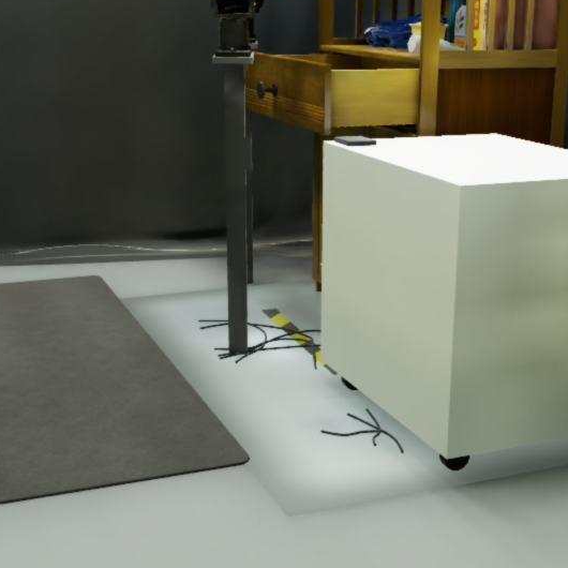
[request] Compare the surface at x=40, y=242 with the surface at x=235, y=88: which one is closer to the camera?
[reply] the surface at x=235, y=88
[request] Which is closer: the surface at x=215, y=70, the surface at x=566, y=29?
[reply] the surface at x=566, y=29
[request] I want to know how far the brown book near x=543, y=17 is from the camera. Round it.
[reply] 2.3 m
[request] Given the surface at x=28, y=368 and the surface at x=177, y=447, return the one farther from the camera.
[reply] the surface at x=28, y=368
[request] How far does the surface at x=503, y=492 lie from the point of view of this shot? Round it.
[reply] 1.7 m
